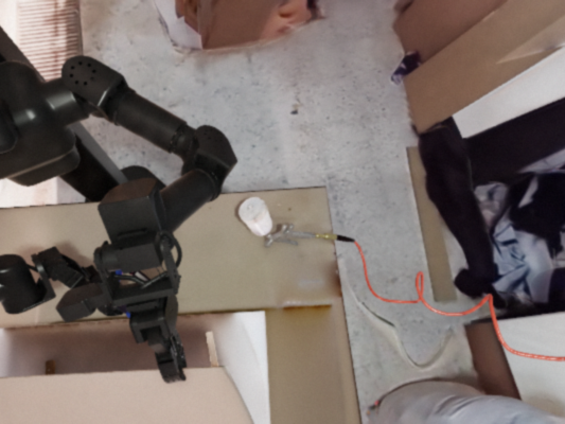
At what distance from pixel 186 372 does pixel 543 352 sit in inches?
72.95

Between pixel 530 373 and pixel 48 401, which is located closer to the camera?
pixel 48 401

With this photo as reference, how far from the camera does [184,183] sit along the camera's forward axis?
0.662 meters

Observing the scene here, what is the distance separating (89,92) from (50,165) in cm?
30.1

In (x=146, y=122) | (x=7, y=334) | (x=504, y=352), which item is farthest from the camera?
(x=504, y=352)

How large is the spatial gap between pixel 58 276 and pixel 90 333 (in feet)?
1.043

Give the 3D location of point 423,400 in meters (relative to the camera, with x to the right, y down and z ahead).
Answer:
(0.646, 0.869, 1.691)

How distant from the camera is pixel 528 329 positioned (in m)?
1.818

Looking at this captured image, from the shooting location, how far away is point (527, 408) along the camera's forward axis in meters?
1.417

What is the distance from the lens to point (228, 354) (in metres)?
1.062

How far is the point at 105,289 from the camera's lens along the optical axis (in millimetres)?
507

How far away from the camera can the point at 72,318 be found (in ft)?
1.677

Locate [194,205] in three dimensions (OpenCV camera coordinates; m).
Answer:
(-0.166, -0.013, 0.660)

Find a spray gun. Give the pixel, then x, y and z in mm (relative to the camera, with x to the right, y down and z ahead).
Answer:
(263, 230), at (-63, 58, 1126)

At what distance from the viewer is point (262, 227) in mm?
1116

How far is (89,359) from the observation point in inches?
40.13

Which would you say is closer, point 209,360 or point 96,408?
point 96,408

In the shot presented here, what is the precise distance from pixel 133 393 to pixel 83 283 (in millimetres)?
342
